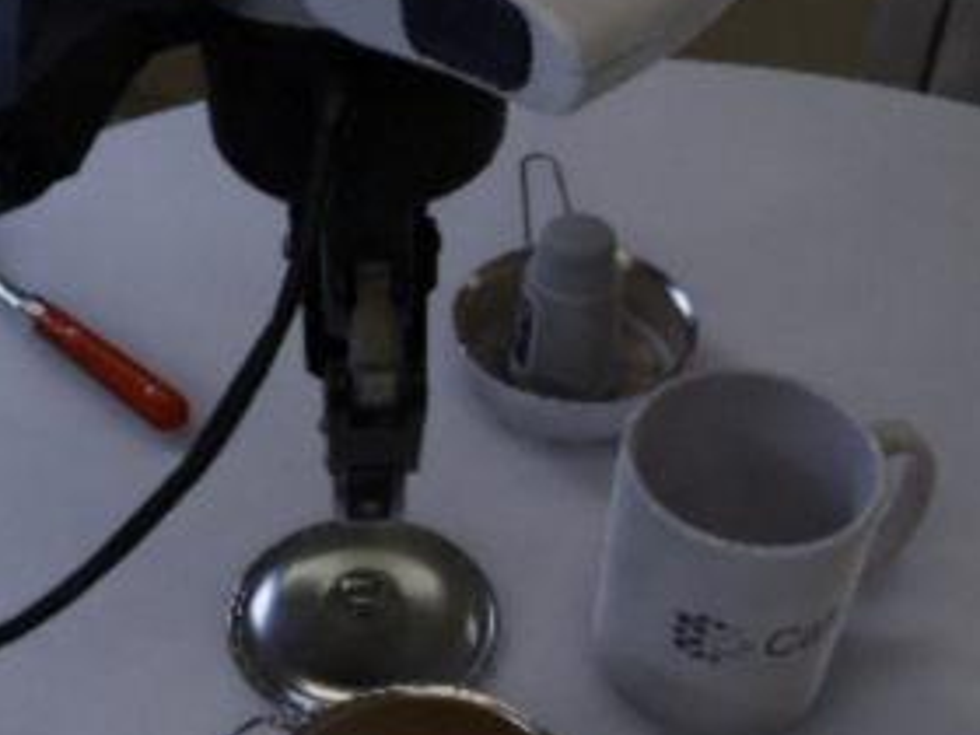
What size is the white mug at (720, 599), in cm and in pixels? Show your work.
Actual size ≈ 12.3 cm
Edges: (668, 728), (811, 381)
Size in pixels = sqrt((811 - 668)^2 + (728 - 381)^2) = 375 px
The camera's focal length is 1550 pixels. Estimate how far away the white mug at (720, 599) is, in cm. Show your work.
Depth = focal length * actual size / size in pixels = 1550 * 12.3 / 375 = 50.8 cm
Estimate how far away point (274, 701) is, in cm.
52.5
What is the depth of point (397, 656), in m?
0.532
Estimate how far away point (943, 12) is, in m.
1.643
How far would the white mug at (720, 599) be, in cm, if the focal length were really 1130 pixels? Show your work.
Depth = focal length * actual size / size in pixels = 1130 * 12.3 / 375 = 37.1 cm
